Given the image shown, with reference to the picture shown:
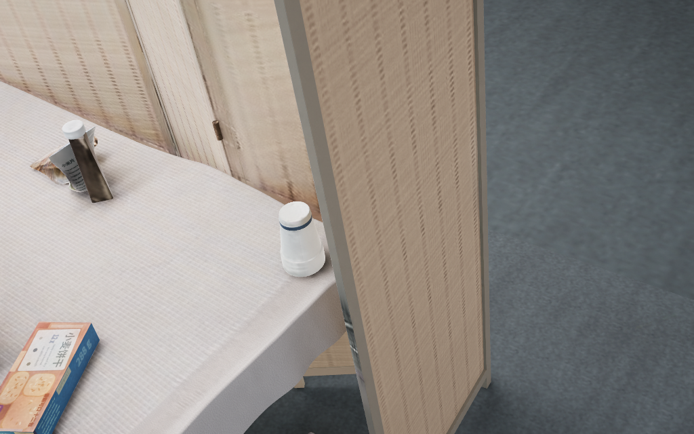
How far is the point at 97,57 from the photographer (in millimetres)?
1985

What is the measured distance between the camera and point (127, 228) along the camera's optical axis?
4.972 feet

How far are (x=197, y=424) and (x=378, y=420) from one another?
0.38 metres

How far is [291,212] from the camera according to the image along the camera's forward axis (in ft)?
4.28

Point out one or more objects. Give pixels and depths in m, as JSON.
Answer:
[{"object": "white bottle", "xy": [296, 254], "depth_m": 1.325}]

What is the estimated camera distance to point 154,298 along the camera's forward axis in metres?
1.36

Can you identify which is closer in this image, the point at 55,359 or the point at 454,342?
the point at 55,359

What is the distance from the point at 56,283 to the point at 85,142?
10.60 inches

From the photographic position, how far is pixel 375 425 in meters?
1.43

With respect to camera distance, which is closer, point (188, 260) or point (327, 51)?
point (327, 51)

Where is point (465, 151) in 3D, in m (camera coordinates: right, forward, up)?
(0.218, 1.463, 0.120)

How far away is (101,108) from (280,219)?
100.4cm

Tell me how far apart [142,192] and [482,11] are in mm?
747

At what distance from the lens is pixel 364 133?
3.628 ft

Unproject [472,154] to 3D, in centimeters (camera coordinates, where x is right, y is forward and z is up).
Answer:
(23.6, 149.8, 11.7)

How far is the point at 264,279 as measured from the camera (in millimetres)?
1363

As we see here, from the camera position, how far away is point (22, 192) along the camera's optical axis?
1652 millimetres

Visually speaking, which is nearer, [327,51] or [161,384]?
[327,51]
